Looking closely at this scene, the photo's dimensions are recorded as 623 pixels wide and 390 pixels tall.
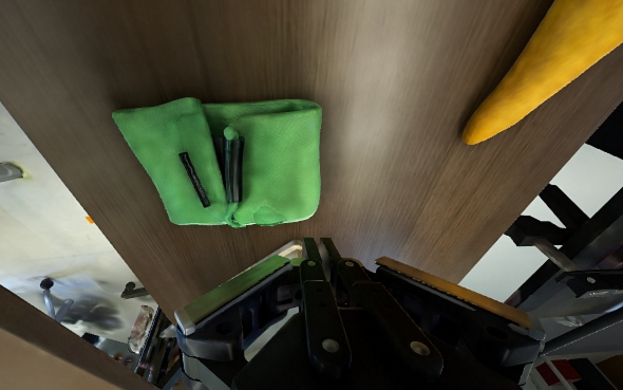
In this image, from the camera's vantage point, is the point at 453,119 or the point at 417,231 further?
the point at 417,231

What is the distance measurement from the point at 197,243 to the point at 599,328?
0.695 m

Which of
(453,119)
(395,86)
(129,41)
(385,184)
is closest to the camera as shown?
(129,41)

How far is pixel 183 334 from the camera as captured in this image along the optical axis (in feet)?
0.222

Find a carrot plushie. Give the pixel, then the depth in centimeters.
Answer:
(573, 42), 15.7 centimeters

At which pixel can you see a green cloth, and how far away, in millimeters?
[281,167], 174 millimeters

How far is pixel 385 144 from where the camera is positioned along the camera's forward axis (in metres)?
0.211

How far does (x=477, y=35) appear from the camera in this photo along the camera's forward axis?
175mm

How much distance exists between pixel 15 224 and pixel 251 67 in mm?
1674

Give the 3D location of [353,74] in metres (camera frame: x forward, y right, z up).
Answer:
(0.174, 0.023, 0.080)

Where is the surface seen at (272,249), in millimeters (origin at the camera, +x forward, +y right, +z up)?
(273, -52, -67)

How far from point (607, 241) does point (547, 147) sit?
0.198 m

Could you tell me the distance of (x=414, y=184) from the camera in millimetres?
242

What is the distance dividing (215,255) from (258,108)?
184 millimetres

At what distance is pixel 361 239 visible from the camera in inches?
11.09

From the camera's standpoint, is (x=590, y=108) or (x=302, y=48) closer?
(x=302, y=48)

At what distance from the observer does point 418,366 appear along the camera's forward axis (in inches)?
2.58

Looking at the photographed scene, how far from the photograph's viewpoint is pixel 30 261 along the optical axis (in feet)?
3.564

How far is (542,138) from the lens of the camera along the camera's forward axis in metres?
0.233
